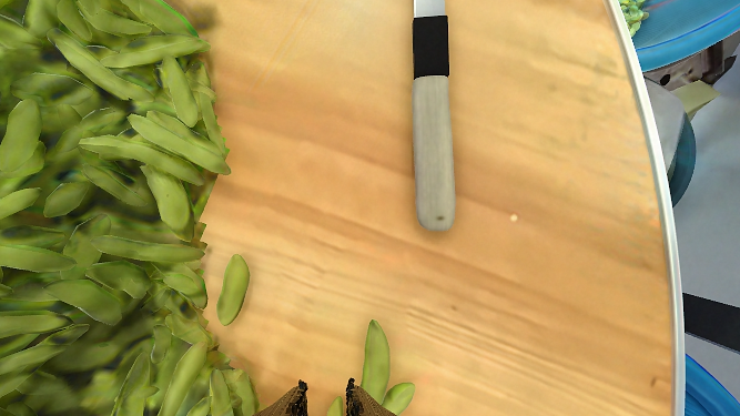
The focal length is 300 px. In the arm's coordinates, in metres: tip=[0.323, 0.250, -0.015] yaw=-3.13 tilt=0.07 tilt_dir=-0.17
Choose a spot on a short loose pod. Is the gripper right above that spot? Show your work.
Short loose pod: pixel (232, 294)
Where the gripper would land: (334, 350)
Gap right in the image: about -0.056 m
Gap up in the image: about 0.033 m
Image right, in the arm's axes = (cos(yaw), sin(yaw)) = (cos(-3.13), sin(-3.13)) = (-1.000, -0.012)
Image up, in the arm's axes = (-sin(yaw), cos(yaw)) = (0.012, -1.000)
Move = gap right * image right + gap up * image up = -0.056 * (-1.000, -0.012) + 0.033 * (0.012, -1.000) = (0.056, -0.032) m
Target = tip + move = (0.323, 0.250) + (0.056, -0.032) = (0.379, 0.218) m
Length of the move = sqrt(0.056^2 + (-0.032)^2) = 0.064 m
Lined up (within 0.02 m)? 0.064 >= 0.02, so no
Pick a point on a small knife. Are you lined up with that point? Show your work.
Small knife: pixel (433, 117)
Where the gripper would land: (334, 350)
Gap right in the image: about 0.051 m
Gap up in the image: about 0.127 m
Image right, in the arm's axes = (cos(yaw), sin(yaw)) = (cos(-3.13), sin(-3.13)) = (-1.000, -0.012)
Image up, in the arm's axes = (-sin(yaw), cos(yaw)) = (0.012, -1.000)
Move = gap right * image right + gap up * image up = 0.051 * (-1.000, -0.012) + 0.127 * (0.012, -1.000) = (-0.049, -0.128) m
Target = tip + move = (0.323, 0.250) + (-0.049, -0.128) = (0.274, 0.122) m
Length of the move = sqrt((-0.049)^2 + (-0.128)^2) = 0.137 m
Lined up (within 0.02 m)? 0.137 >= 0.02, so no
